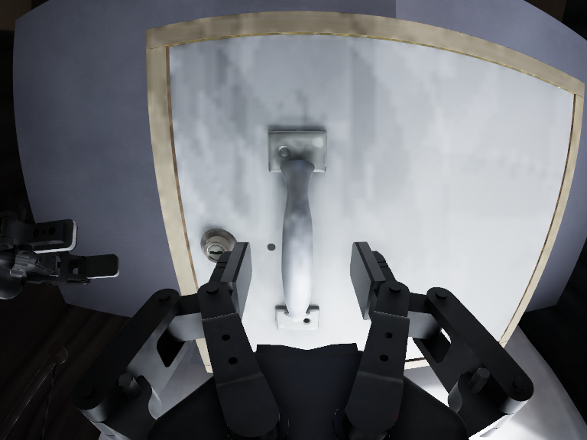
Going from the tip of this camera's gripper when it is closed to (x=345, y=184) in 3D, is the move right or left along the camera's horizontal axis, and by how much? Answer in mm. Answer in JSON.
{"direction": "right", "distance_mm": 24}

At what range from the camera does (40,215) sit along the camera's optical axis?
1.243 ft

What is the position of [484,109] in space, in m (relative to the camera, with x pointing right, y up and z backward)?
(0.111, 0.064, -0.127)

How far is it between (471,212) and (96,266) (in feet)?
1.061

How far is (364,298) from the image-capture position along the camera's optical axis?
0.383 ft

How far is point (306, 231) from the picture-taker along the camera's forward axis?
0.133 meters

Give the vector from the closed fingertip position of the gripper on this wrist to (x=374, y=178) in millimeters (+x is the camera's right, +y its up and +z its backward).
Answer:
(40, 44, -3)

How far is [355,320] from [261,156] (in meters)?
0.130

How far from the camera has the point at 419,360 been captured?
0.211 m

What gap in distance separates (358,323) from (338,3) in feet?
1.127

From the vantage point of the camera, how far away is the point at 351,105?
0.131 m

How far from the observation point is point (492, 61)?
4.53 inches

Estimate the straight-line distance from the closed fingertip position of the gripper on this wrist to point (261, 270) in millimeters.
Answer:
38

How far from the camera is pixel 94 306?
463 mm

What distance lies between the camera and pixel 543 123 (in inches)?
4.99

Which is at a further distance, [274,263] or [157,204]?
[157,204]

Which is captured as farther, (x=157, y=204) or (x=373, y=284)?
(x=157, y=204)

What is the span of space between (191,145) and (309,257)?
86 millimetres

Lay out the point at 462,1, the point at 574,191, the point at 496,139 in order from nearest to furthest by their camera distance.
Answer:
1. the point at 496,139
2. the point at 462,1
3. the point at 574,191

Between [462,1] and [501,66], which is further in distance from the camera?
[462,1]

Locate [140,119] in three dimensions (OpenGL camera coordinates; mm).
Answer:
(-206, 135, -321)

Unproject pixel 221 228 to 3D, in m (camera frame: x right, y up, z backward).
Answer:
(-0.042, -0.005, -0.160)

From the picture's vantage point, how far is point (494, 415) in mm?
52

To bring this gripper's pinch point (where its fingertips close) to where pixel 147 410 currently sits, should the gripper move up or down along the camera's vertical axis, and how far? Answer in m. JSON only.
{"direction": "down", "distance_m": 0.033}

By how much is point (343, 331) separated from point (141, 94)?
362 millimetres

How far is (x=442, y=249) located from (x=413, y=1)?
0.314 metres

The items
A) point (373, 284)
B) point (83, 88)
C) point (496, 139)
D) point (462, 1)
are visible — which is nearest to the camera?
point (373, 284)
